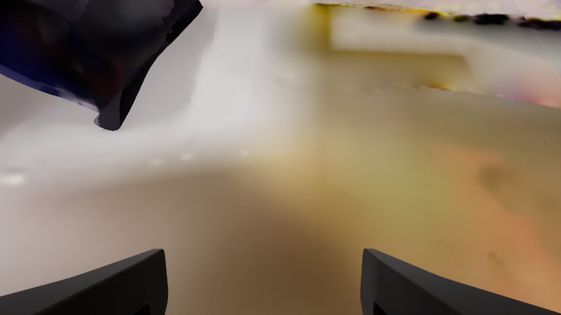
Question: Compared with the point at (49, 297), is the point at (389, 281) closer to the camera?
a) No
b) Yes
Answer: a

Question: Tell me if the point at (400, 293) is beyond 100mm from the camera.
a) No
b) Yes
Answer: a

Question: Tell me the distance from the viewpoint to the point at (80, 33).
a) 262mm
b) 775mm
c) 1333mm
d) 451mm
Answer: a

